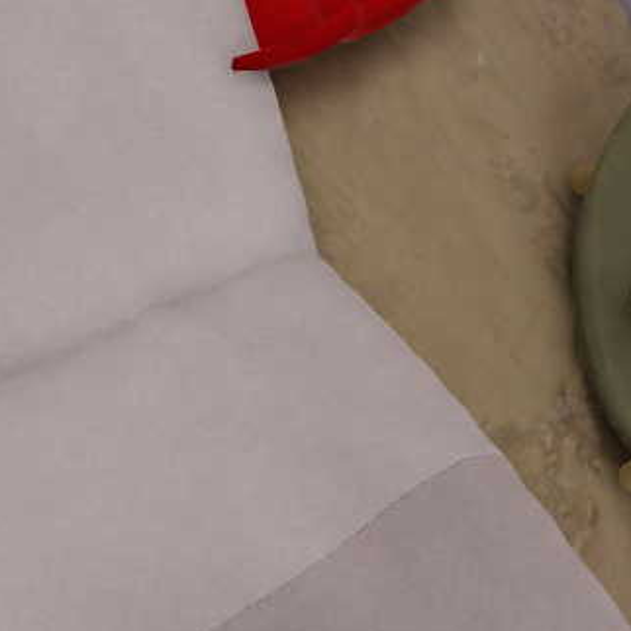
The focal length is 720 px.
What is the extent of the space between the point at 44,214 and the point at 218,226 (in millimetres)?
52

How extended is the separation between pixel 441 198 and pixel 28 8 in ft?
0.565

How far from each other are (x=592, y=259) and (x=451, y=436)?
0.208m

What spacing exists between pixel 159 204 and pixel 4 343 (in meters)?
0.064

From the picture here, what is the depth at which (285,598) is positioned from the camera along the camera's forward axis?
0.126 metres

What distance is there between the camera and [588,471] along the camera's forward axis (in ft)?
1.081

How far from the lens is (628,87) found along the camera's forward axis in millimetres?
430

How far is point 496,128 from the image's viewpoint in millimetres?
353

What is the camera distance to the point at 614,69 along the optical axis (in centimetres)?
42.6

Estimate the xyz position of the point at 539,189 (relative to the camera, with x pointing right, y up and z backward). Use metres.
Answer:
(0.112, 0.061, -0.361)

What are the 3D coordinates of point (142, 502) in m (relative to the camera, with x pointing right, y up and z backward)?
(-0.036, -0.039, -0.148)

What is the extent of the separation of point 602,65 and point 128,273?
32.7cm

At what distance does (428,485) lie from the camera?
5.68 inches

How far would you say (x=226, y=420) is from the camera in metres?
0.171

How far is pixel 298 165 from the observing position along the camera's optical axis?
0.282 meters

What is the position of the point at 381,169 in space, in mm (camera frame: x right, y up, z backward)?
(28, 59, -305)

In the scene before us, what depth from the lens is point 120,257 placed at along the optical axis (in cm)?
21.2
